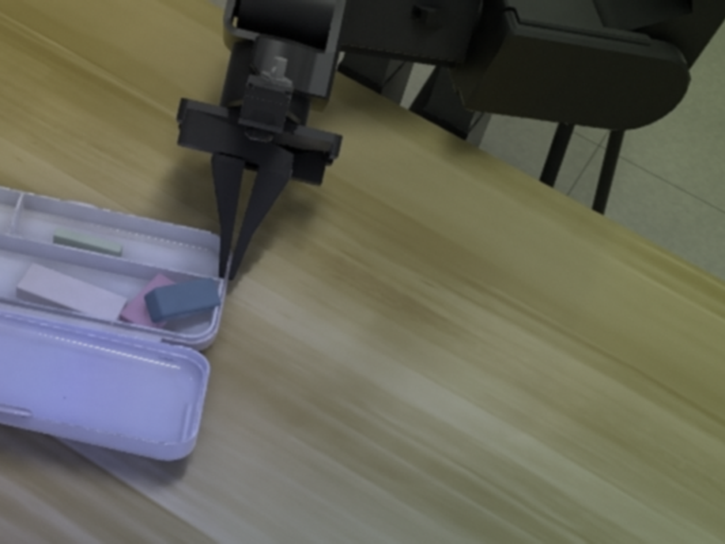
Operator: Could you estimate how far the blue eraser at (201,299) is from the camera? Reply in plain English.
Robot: Estimated at 771 mm.
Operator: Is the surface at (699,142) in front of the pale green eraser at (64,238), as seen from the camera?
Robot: nope
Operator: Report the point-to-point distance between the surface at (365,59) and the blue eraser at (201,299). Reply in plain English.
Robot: Estimated: 490 mm.
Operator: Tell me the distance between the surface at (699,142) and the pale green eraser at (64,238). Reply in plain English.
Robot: 1658 mm
